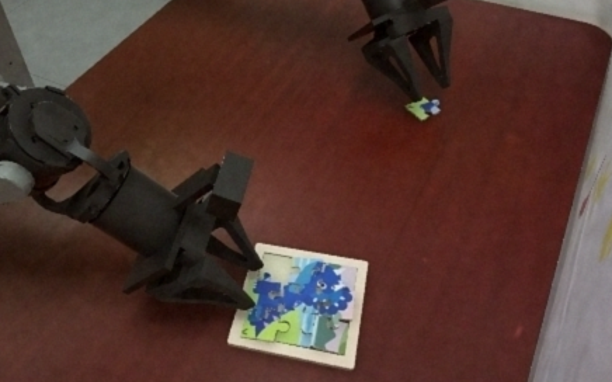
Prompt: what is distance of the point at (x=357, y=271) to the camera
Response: 22 inches

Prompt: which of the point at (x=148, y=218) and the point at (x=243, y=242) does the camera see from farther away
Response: The point at (x=243, y=242)

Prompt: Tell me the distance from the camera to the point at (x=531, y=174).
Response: 25 inches

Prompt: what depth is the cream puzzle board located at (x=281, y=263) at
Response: 22 inches

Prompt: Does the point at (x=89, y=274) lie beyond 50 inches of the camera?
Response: Nope

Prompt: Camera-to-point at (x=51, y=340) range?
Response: 20 inches

